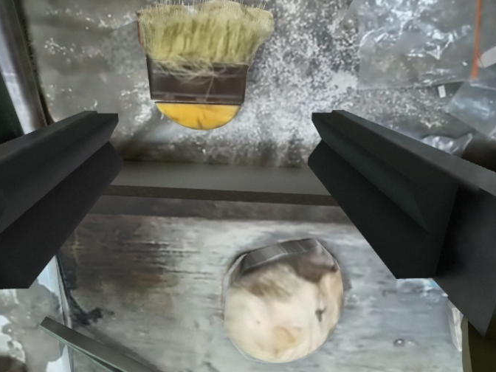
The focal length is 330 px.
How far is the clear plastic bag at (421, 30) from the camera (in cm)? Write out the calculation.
Physical size ≈ 10.0 cm
Edge pixels: (332, 40), (476, 25)
Size in the image = √((476 − 332)² + (40 − 25)²) = 145 px
Distance from the camera = focal length × physical size ÷ size in the image = 330 × 10.0 ÷ 145 = 22.8 cm
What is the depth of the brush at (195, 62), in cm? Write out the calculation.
Physical size ≈ 8.0 cm
Edge pixels: (147, 70), (256, 52)
Size in the image = √((256 − 147)² + (70 − 52)²) = 110 px
Distance from the camera = focal length × physical size ÷ size in the image = 330 × 8.0 ÷ 110 = 24.0 cm
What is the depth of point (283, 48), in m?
0.249
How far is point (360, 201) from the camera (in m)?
0.084
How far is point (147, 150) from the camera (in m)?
0.278
